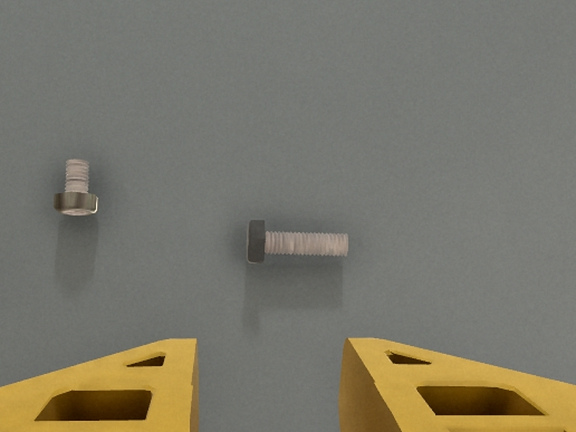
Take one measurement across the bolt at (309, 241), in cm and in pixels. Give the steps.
True size ≈ 2.6 cm
Edges: (246, 241), (348, 241)
Size in pixels = 348 - 246 = 102 px
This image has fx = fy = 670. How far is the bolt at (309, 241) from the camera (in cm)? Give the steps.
Distance = focal length * true size / size in pixels = 670 * 2.6 / 102 = 17.1 cm
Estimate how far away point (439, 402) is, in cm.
7.6
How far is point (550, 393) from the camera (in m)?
0.07
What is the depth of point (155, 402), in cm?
6.9
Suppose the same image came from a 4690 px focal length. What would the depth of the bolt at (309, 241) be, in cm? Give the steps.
Distance = focal length * true size / size in pixels = 4690 * 2.6 / 102 = 119.5 cm
